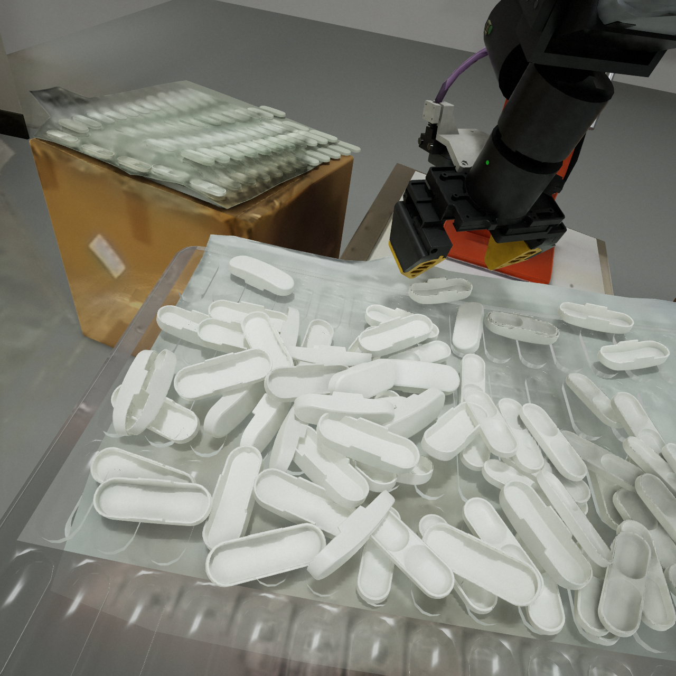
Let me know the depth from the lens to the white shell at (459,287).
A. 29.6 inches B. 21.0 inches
B
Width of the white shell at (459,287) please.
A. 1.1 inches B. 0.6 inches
A
